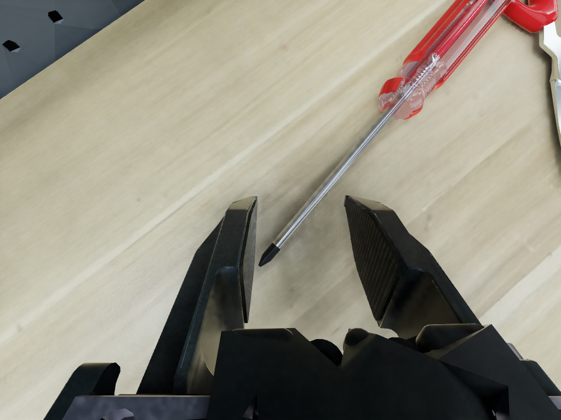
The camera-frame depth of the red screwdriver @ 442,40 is 10.7cm.
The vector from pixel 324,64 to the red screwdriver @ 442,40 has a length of 5.4cm.
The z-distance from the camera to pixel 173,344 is 4.8cm.
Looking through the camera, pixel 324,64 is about 12.9cm away.
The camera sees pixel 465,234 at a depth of 12.3cm.
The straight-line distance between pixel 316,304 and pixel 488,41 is 17.3cm.
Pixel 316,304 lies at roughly 11.8cm from the camera.
